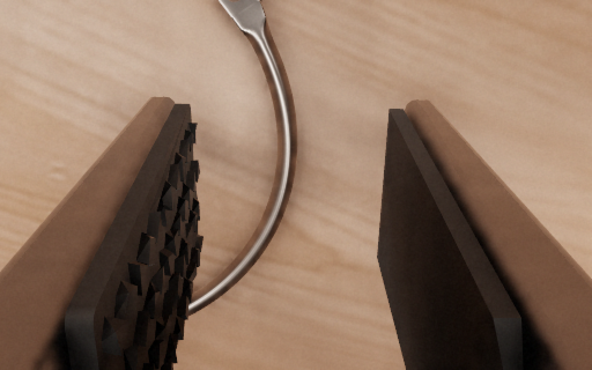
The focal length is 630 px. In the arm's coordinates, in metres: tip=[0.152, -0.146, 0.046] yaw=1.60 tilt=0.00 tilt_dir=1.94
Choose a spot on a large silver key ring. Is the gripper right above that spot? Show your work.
Large silver key ring: at (287, 160)
Going straight down, the gripper lands at: (288, 140)
Offset right in the picture ≈ 0.000 m
Offset up in the picture ≈ -0.004 m
Picture right, in the arm's axes = (cos(yaw), sin(yaw)) = (cos(1.60), sin(1.60)) = (-0.029, 1.000)
Picture up, in the arm's axes = (-sin(yaw), cos(yaw)) = (-1.000, -0.029)
Move = offset right × picture right + offset up × picture up = 0.000 × (-0.029, 1.000) + (-0.004) × (-1.000, -0.029) = (0.004, 0.000) m
Target = tip + move = (0.152, -0.146) + (0.004, 0.000) = (0.156, -0.146) m
Distance to move = √(0.004² + 0.000²) = 0.004 m
Lined up (within 0.02 m)? 0.004 < 0.02, so yes
